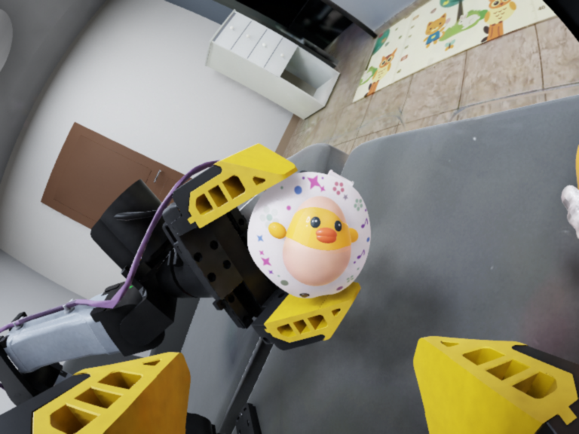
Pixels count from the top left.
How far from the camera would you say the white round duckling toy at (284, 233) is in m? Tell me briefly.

Roughly 0.14 m.

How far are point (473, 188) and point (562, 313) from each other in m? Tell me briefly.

Close to 0.16 m.

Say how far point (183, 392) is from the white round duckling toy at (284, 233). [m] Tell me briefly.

Around 0.09 m, point to point.

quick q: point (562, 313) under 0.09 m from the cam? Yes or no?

No

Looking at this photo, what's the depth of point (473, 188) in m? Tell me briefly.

Looks like 0.25 m.

